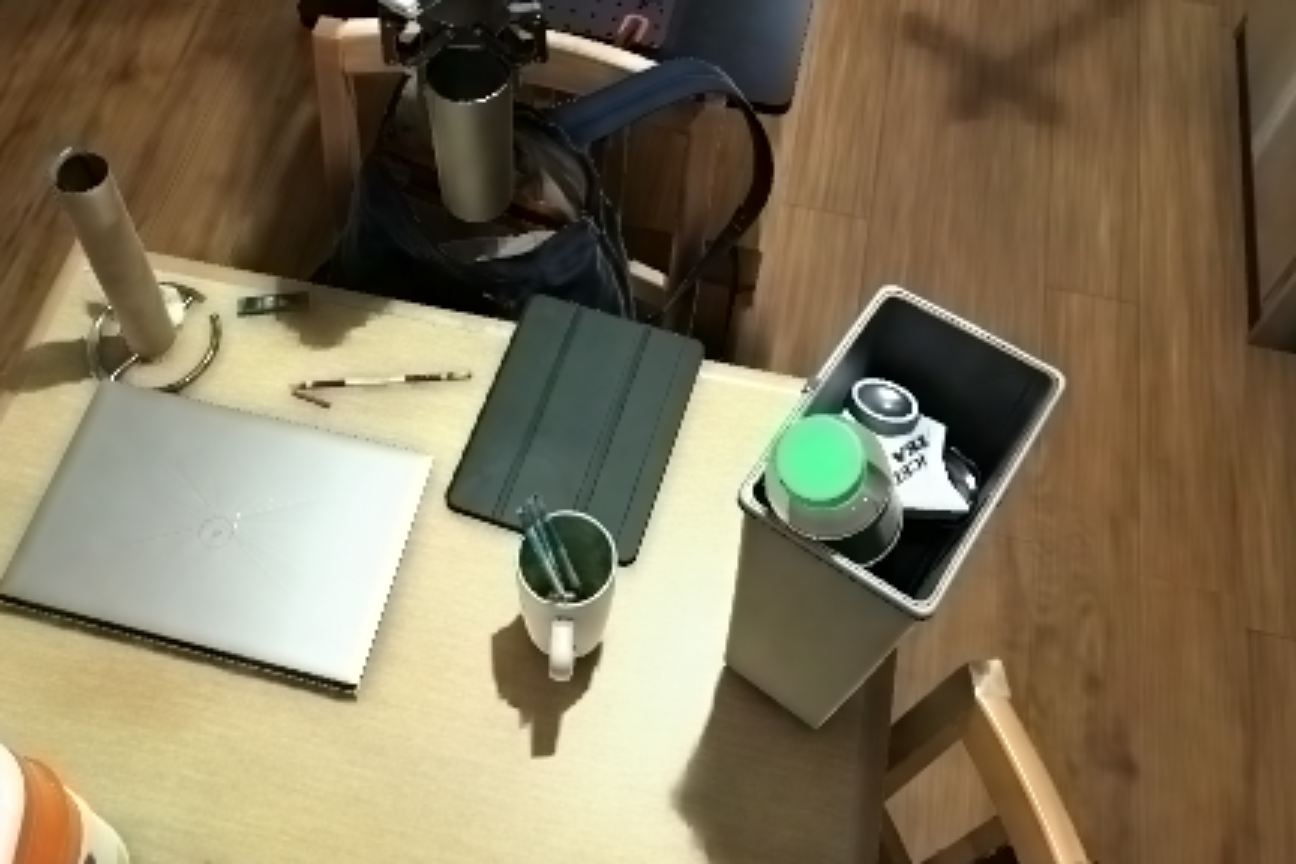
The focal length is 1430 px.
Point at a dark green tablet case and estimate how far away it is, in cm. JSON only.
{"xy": [586, 415], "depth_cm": 140.5}
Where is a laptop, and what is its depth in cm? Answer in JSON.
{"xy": [223, 538], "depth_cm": 132.5}
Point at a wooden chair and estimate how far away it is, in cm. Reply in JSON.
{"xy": [976, 706], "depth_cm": 116.4}
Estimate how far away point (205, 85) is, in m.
2.672
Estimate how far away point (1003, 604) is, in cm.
210.3
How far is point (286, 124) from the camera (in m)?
2.618
